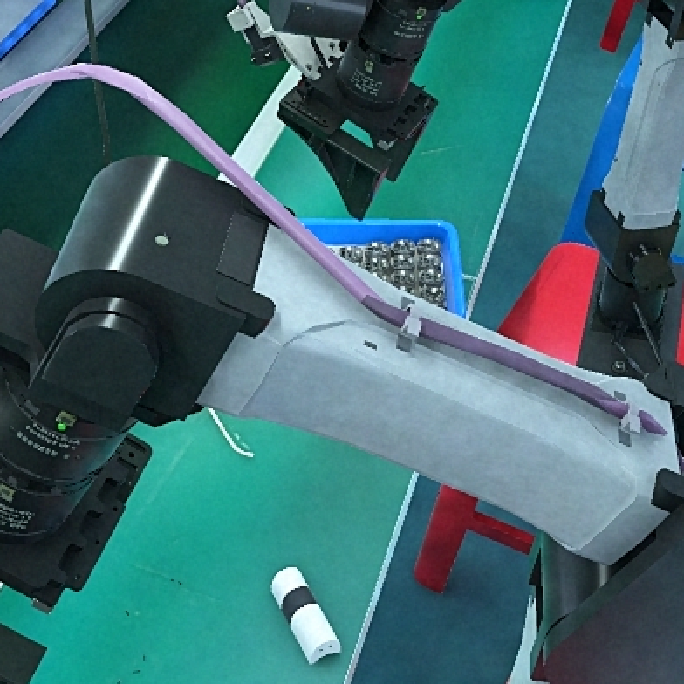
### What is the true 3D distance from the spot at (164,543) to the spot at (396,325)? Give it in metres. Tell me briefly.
approx 0.640 m

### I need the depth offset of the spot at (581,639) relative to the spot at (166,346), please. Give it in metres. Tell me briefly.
Something like 0.077 m.

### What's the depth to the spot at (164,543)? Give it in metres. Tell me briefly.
Somewhere near 1.007 m.

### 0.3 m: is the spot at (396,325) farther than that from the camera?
Yes.

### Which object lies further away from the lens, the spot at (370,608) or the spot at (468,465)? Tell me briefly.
The spot at (370,608) sits farther back.

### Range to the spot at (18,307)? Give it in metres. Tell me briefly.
I'd say 0.424 m.

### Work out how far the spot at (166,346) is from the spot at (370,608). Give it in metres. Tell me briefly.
Roughly 0.617 m in a straight line.

